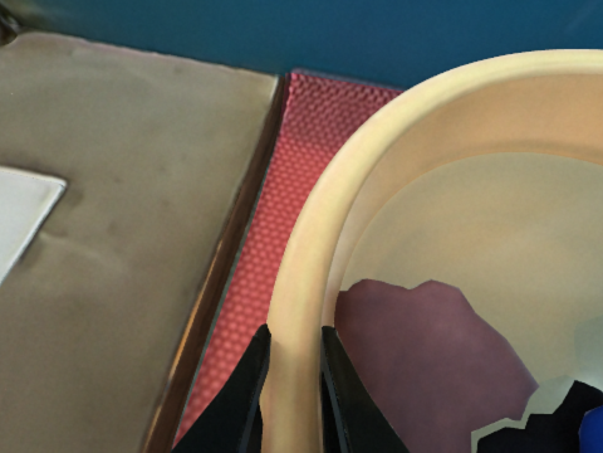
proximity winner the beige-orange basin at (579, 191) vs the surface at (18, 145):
the beige-orange basin at (579, 191)
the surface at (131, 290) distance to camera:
196 millimeters
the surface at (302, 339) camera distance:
86 millimeters
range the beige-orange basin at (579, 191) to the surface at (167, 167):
338 millimeters
